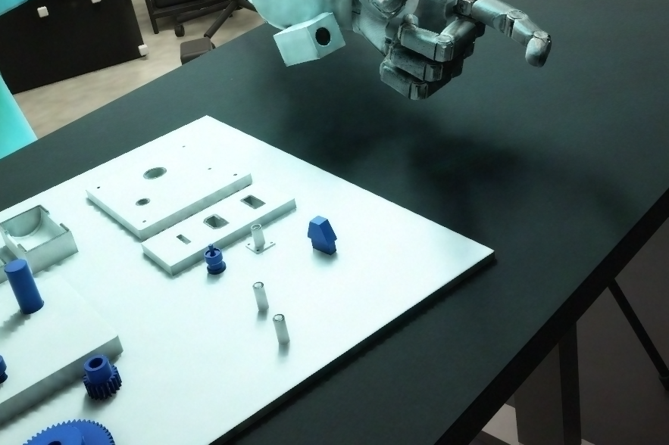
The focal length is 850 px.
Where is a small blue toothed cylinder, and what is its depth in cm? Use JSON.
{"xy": [103, 385], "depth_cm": 52.2}
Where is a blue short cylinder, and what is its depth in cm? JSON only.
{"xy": [211, 259], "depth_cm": 61.4}
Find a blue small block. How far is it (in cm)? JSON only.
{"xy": [323, 238], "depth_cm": 60.6}
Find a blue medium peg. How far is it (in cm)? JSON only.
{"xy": [24, 290], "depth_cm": 59.0}
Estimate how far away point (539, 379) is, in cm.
123.2
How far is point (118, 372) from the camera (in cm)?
53.2
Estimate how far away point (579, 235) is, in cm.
58.8
